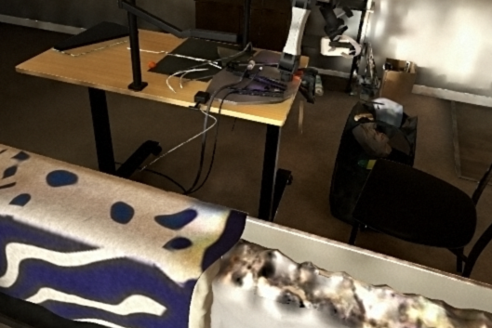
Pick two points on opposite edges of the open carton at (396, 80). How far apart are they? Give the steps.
Real size: about 26.4 cm
Opposite edges: (381, 78), (413, 84)
Apparent size = sqrt((413 - 381)^2 + (84 - 78)^2) = 33 px
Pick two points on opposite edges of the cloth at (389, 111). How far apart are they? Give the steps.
Real size: about 15.9 cm
Opposite edges: (373, 106), (402, 116)
Apparent size = sqrt((402 - 373)^2 + (116 - 106)^2) = 31 px
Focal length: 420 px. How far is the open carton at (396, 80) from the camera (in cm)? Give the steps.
Distance from the camera = focal length * real size / apparent size = 420 * 26.4 / 33 = 336.0 cm
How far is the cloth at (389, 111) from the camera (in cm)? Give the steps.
Distance from the camera = focal length * real size / apparent size = 420 * 15.9 / 31 = 215.4 cm
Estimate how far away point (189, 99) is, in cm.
164.3
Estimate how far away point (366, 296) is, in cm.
94.3
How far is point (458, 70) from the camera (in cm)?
350.8
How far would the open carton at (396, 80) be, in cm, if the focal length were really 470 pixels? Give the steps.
Distance from the camera = focal length * real size / apparent size = 470 * 26.4 / 33 = 376.0 cm
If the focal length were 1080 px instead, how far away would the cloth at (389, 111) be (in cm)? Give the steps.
Distance from the camera = focal length * real size / apparent size = 1080 * 15.9 / 31 = 553.9 cm
